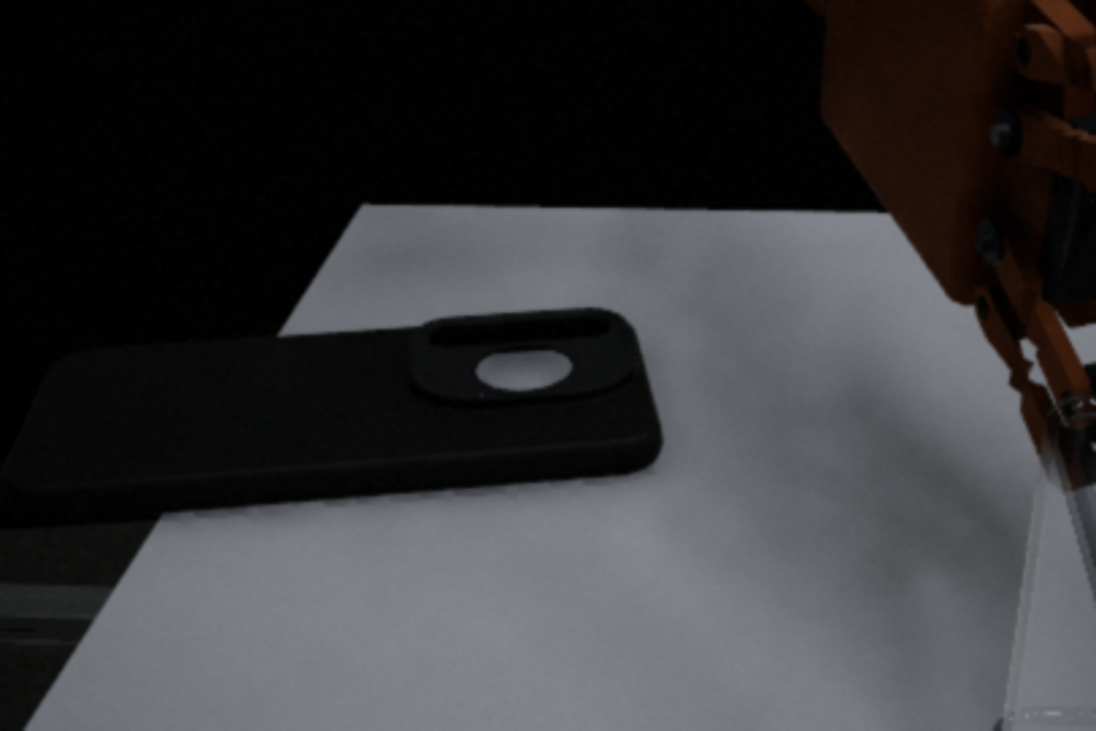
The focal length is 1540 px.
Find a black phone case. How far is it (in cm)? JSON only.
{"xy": [354, 400], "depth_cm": 41.3}
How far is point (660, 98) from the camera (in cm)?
144.7
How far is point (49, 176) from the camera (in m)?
1.416
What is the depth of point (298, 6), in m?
1.371
